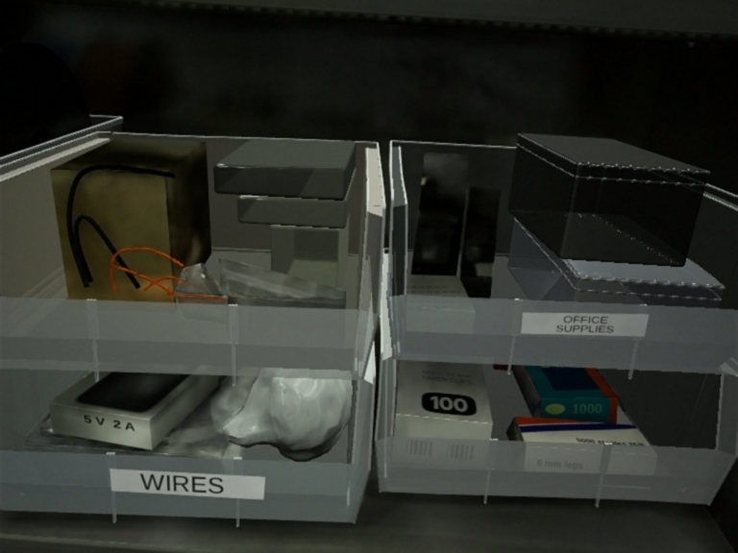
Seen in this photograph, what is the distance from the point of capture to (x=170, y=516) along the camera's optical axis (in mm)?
468

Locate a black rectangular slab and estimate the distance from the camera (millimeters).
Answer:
[450, 201], 555 millimeters

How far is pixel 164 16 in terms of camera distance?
64.8 cm

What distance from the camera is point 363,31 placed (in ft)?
2.114

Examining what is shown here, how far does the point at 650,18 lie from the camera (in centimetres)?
30.1

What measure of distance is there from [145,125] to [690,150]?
566 mm

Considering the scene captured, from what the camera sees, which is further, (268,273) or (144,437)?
(268,273)

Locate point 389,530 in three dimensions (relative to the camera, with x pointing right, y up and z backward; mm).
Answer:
(16, -193, -468)

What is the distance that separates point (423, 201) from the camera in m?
0.559

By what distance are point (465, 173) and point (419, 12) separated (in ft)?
0.845

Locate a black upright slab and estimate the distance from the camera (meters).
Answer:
(475, 244), 0.564 meters

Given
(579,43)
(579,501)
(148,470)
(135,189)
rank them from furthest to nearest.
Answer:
(579,43) > (579,501) > (135,189) > (148,470)

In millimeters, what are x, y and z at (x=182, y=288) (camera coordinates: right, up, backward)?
(-129, -8, -425)

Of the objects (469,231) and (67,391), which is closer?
(67,391)

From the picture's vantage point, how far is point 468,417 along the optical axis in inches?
20.50

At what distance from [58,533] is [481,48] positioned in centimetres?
58.1

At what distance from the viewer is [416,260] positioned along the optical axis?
1.868ft

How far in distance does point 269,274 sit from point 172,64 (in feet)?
1.051

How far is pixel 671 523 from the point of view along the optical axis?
0.491m
